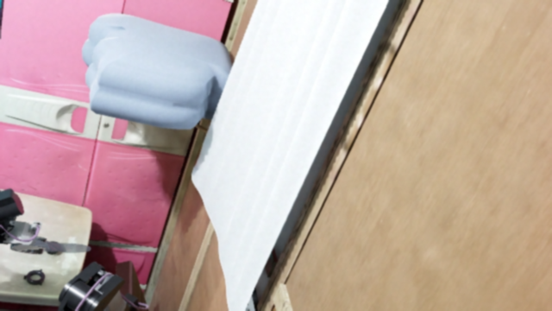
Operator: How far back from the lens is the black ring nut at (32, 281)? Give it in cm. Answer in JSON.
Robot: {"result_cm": 163.6}
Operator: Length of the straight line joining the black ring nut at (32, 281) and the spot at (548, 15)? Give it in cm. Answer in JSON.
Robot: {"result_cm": 159.8}
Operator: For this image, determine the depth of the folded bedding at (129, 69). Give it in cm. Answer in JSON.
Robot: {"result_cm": 135.0}
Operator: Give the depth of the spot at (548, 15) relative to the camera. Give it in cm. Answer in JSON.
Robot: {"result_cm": 54.5}
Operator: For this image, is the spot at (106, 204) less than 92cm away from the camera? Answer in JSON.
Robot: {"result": false}
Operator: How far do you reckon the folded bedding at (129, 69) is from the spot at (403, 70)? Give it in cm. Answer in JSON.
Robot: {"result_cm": 80.4}
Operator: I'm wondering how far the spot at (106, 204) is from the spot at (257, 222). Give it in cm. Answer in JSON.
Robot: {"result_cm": 116.8}
